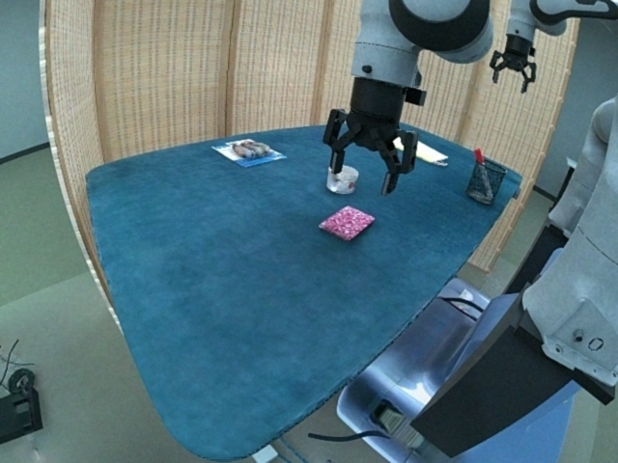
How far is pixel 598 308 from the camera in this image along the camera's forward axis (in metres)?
0.216

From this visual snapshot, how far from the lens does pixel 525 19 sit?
18.92 inches

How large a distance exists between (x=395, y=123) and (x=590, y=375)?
0.449 metres

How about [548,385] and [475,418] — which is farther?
[475,418]

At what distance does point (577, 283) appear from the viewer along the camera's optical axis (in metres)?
0.243

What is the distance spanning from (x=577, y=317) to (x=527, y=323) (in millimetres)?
74

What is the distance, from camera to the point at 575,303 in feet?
0.776

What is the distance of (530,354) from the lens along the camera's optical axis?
0.298 meters

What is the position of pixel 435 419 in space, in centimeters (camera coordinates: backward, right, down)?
(-47.2, 26.2, 39.1)

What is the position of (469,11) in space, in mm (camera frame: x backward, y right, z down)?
(-166, 136, -186)

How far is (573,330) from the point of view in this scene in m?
0.246

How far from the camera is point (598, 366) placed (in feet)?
0.724

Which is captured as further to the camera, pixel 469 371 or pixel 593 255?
pixel 469 371

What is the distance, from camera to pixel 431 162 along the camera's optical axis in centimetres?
84.2

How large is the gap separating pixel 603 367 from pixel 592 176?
535 millimetres

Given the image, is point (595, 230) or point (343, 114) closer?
point (595, 230)

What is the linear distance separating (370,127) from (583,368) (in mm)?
456
